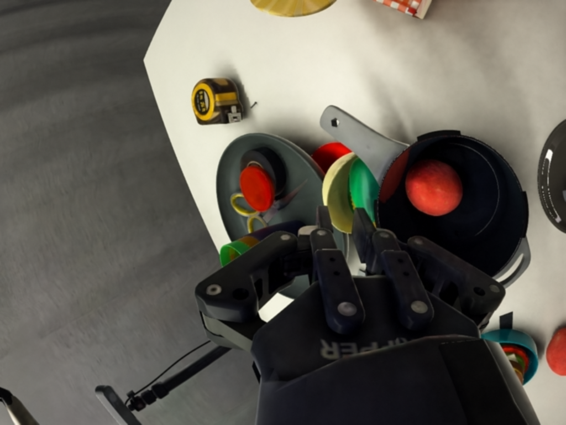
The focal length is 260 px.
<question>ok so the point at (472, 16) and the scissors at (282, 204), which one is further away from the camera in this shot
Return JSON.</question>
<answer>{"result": "scissors at (282, 204)"}</answer>
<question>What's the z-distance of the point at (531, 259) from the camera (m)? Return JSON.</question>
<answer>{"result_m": 0.168}</answer>
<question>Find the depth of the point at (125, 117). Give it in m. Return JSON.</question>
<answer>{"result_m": 0.850}</answer>
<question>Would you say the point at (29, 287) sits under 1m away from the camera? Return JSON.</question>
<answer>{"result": true}</answer>
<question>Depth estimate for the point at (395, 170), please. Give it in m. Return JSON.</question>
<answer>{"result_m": 0.187}</answer>
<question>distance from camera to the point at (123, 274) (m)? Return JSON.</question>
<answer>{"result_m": 0.763}</answer>
